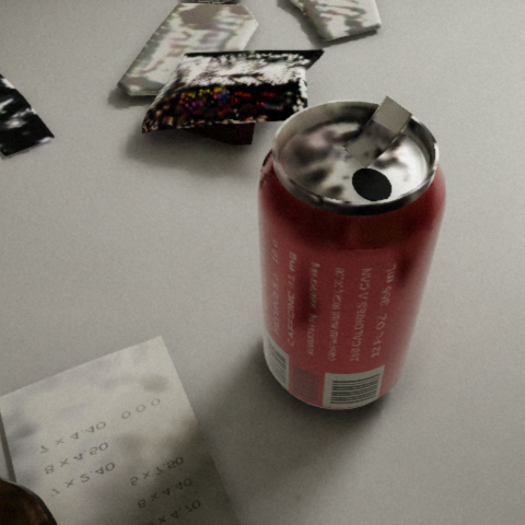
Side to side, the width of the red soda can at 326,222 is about 0.062 metres.
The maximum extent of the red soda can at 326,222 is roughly 0.125 metres.
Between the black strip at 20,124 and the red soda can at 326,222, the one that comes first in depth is the red soda can.
